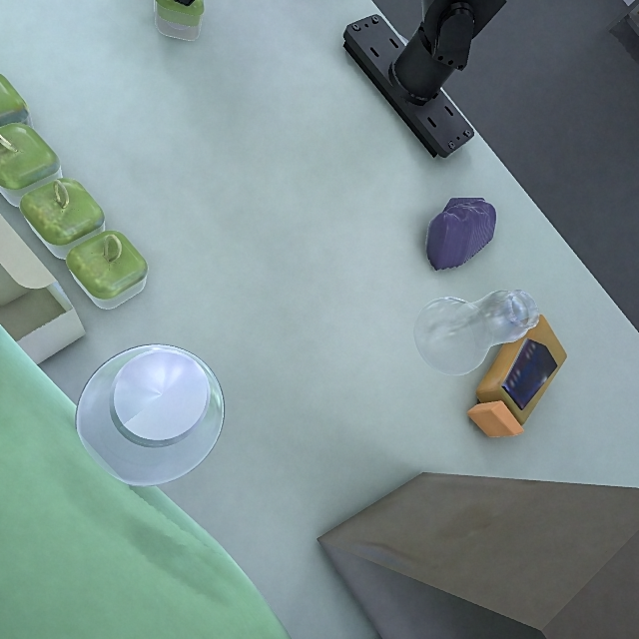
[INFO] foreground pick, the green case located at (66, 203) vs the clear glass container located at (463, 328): the green case
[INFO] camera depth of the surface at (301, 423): 0.369 m
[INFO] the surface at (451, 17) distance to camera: 0.400 m
